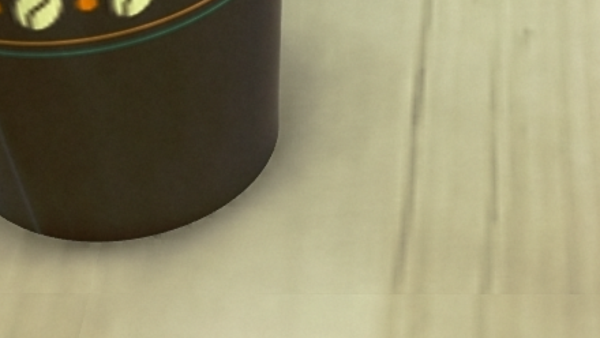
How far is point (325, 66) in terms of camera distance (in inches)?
12.80

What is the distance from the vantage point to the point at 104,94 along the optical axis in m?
0.265

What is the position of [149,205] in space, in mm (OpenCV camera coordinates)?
(-26, 6, 285)

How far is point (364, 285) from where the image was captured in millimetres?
278

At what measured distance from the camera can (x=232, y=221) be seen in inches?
11.52

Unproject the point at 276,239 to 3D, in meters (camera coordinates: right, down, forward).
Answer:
(-0.004, 0.012, 0.288)

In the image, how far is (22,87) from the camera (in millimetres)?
264

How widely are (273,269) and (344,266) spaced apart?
12 millimetres

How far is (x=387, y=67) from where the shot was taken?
323 mm

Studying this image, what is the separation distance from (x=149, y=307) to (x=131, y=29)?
1.97 inches

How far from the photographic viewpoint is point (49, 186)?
0.923ft

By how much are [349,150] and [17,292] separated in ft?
0.220

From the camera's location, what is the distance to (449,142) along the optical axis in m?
0.305

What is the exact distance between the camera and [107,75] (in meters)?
0.262

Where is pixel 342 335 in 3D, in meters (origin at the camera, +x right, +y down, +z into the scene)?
(0.007, 0.028, 0.269)
